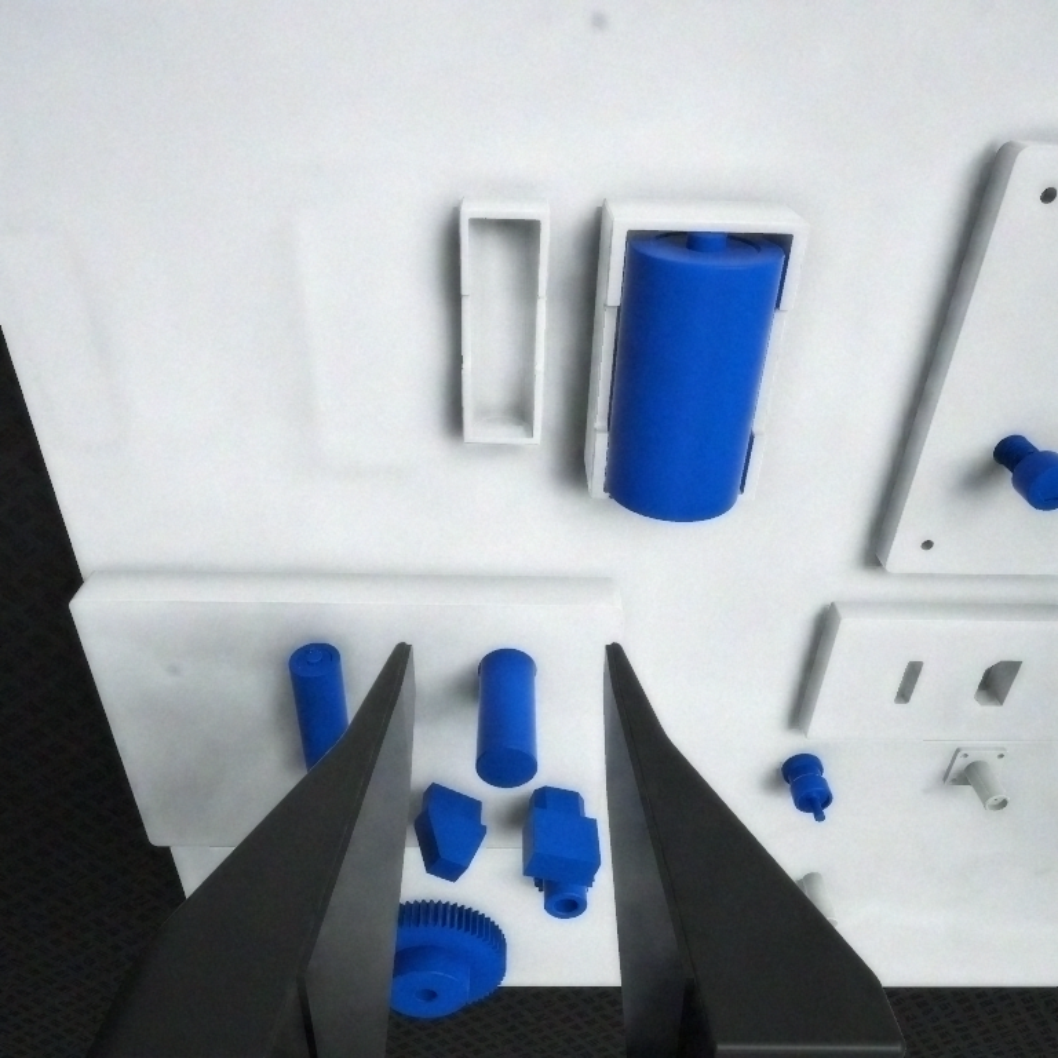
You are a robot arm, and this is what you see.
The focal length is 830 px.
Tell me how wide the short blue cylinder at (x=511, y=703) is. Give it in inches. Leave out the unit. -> 0.6
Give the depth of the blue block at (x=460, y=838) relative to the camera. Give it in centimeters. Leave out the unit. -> 25.3
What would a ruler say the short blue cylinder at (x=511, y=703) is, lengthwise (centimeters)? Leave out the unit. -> 3.9
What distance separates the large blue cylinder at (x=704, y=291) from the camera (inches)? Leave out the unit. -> 6.4
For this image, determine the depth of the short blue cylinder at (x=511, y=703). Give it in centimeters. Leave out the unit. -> 21.9
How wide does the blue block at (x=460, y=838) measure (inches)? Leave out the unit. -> 0.8
